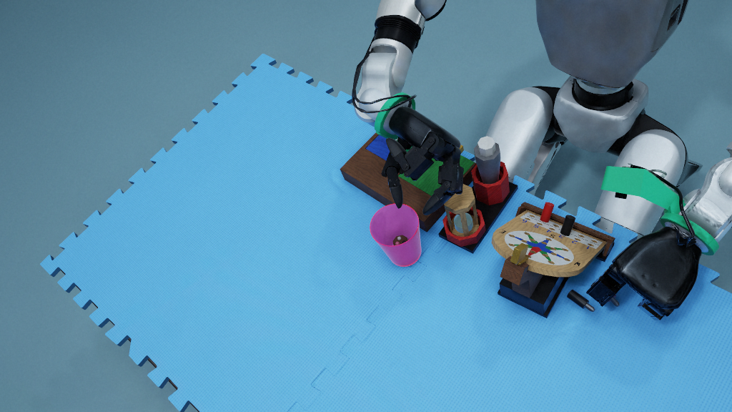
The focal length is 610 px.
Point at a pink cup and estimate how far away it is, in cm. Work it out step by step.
Position in the image: (389, 220)
Edges: (381, 208), (419, 256)
Apparent size = sqrt((419 - 381)^2 + (256 - 208)^2) = 61 px
True size: about 9.8 cm
Depth = focal length * true size / apparent size = 610 * 9.8 / 61 = 98.0 cm
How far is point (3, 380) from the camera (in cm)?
146.7
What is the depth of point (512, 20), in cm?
171.4
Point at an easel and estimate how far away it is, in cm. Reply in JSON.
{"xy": [539, 299], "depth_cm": 81.9}
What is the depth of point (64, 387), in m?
1.41
